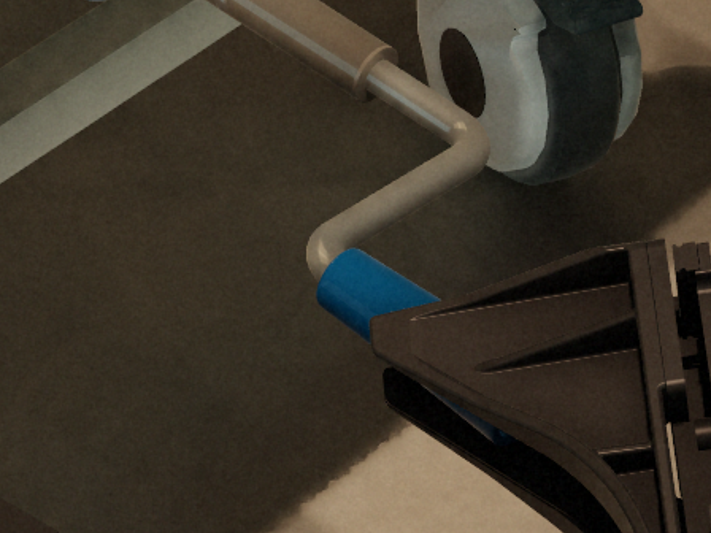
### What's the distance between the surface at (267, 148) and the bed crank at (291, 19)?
58 cm

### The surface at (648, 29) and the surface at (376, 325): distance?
80 cm

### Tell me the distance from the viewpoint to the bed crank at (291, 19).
121 cm

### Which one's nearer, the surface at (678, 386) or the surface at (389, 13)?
the surface at (678, 386)

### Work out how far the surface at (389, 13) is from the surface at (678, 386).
84 cm

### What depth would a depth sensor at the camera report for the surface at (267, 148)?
179 cm

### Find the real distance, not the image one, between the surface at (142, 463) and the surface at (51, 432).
4 cm

